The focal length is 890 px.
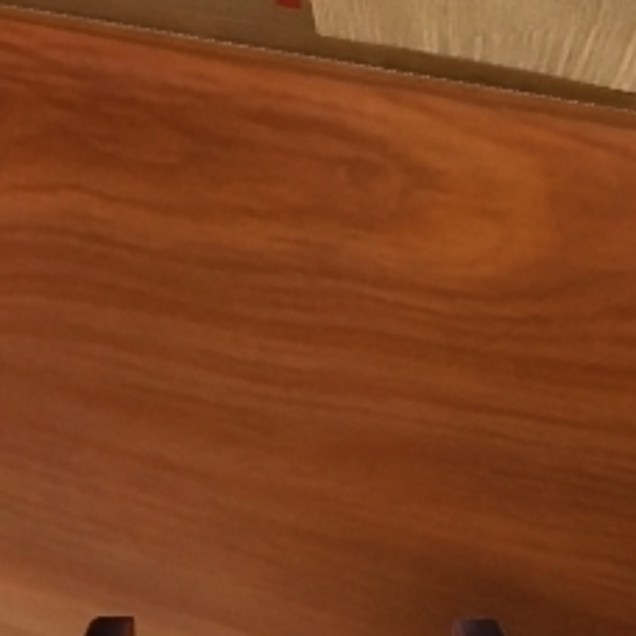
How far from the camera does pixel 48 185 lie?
253mm

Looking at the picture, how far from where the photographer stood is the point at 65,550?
222 millimetres

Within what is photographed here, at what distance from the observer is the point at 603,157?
23.7cm

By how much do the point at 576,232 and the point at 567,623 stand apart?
96mm

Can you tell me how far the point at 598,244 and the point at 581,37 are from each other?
0.051 meters

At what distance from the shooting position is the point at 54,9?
0.927ft

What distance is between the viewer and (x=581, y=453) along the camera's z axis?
0.708 ft

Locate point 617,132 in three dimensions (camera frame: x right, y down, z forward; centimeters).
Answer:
(7.7, -4.7, 23.9)

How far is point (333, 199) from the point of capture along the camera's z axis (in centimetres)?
24.2

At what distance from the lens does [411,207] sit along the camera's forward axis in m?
0.239

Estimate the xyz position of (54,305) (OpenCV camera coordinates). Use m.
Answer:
(-0.073, -0.003, 0.242)

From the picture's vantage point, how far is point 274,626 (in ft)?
0.694

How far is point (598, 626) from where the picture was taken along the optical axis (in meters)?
0.204

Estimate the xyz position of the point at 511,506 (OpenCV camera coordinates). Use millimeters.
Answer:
(46, 45, 214)

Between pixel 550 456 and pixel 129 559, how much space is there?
107mm
